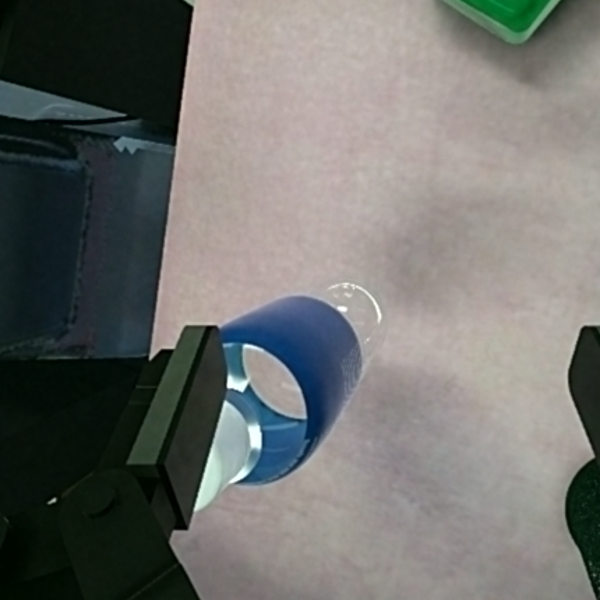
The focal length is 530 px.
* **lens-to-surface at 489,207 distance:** 32.1 centimeters
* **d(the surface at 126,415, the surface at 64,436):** 67.4 centimeters
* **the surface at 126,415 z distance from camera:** 11.3 centimeters
